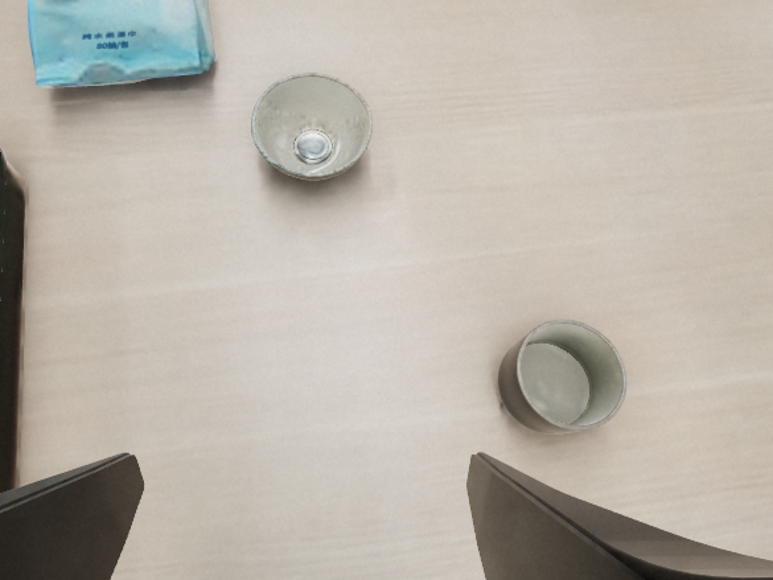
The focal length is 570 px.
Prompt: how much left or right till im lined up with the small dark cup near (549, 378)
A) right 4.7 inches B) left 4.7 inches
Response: A

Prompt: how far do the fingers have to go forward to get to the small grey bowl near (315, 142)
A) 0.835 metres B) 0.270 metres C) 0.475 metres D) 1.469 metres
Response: B

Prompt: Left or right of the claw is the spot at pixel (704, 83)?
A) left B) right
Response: B

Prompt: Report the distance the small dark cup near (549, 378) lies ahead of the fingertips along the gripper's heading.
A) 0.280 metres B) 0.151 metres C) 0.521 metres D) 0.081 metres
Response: B

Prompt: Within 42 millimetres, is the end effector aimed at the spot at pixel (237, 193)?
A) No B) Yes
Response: A

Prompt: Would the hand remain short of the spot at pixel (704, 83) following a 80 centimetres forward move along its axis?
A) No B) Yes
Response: A

